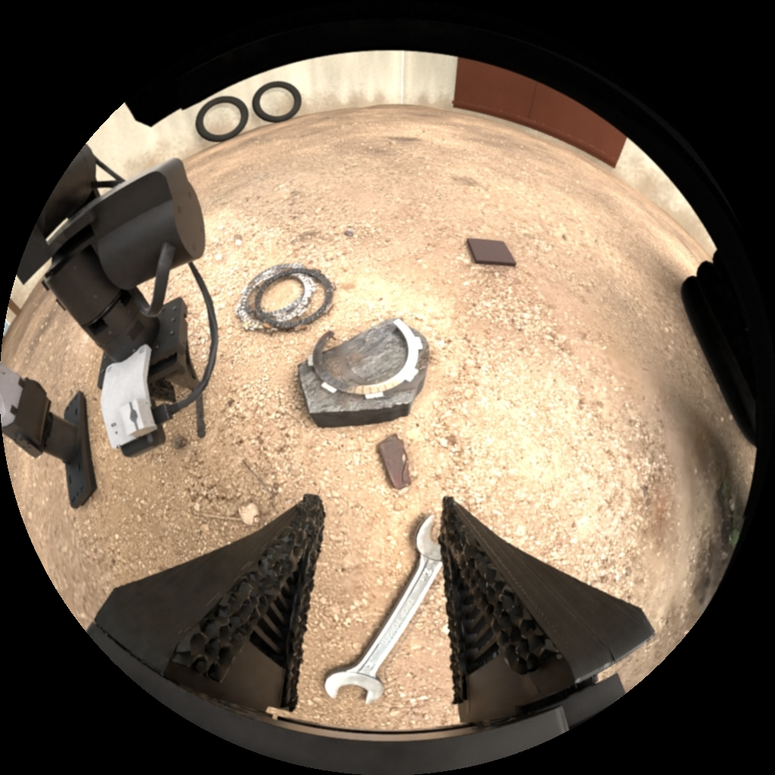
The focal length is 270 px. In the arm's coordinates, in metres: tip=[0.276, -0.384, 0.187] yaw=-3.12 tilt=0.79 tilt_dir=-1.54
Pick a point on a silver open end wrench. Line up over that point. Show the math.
Silver open end wrench: at (410, 593)
Where the gripper would land: (384, 511)
Offset right in the image ≈ 0.025 m
Offset up in the image ≈ -0.079 m
Image right, in the arm's axes = (cos(yaw), sin(yaw)) = (cos(-3.12), sin(-3.12)) = (-1.000, -0.022)
Image up, in the arm's axes = (-sin(yaw), cos(yaw)) = (0.022, -1.000)
Move = offset right × image right + offset up × image up = 0.025 × (-1.000, -0.022) + (-0.079) × (0.022, -1.000) = (-0.027, 0.078) m
New position = tip + move = (0.276, -0.384) + (-0.027, 0.078) = (0.249, -0.306) m
Length of the move = √((-0.027)² + 0.078²) = 0.083 m
Already lined up (within 0.02 m)? 0.083 ≥ 0.02, so no
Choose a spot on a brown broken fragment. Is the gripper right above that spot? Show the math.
Brown broken fragment: at (387, 450)
Where the gripper would land: (384, 511)
Offset right in the image ≈ 0.001 m
Offset up in the image ≈ 0.058 m
Image right, in the arm's axes = (cos(yaw), sin(yaw)) = (cos(-3.12), sin(-3.12)) = (-1.000, -0.022)
Image up, in the arm's axes = (-sin(yaw), cos(yaw)) = (0.022, -1.000)
Move = offset right × image right + offset up × image up = 0.001 × (-1.000, -0.022) + 0.058 × (0.022, -1.000) = (0.000, -0.058) m
New position = tip + move = (0.276, -0.384) + (0.000, -0.058) = (0.276, -0.442) m
Length of the move = √(0.000² + (-0.058)²) = 0.058 m
Lined up (within 0.02 m)? 0.058 ≥ 0.02, so no
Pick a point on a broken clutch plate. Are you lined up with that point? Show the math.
Broken clutch plate: at (339, 386)
Where the gripper would land: (384, 511)
Offset right in the image ≈ -0.046 m
Offset up in the image ≈ 0.111 m
Image right, in the arm's axes = (cos(yaw), sin(yaw)) = (cos(-3.12), sin(-3.12)) = (-1.000, -0.022)
Image up, in the arm's axes = (-sin(yaw), cos(yaw)) = (0.022, -1.000)
Move = offset right × image right + offset up × image up = -0.046 × (-1.000, -0.022) + 0.111 × (0.022, -1.000) = (0.048, -0.110) m
New position = tip + move = (0.276, -0.384) + (0.048, -0.110) = (0.324, -0.494) m
Length of the move = √(0.048² + (-0.110)²) = 0.120 m
Lined up (within 0.02 m)? 0.120 ≥ 0.02, so no
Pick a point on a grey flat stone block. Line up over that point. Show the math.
Grey flat stone block: at (351, 367)
Where the gripper would land: (384, 511)
Offset right in the image ≈ -0.037 m
Offset up in the image ≈ 0.137 m
Image right, in the arm's axes = (cos(yaw), sin(yaw)) = (cos(-3.12), sin(-3.12)) = (-1.000, -0.022)
Image up, in the arm's axes = (-sin(yaw), cos(yaw)) = (0.022, -1.000)
Move = offset right × image right + offset up × image up = -0.037 × (-1.000, -0.022) + 0.137 × (0.022, -1.000) = (0.040, -0.136) m
New position = tip + move = (0.276, -0.384) + (0.040, -0.136) = (0.316, -0.520) m
Length of the move = √(0.040² + (-0.136)²) = 0.142 m
Already lined up (within 0.02 m)? 0.142 ≥ 0.02, so no
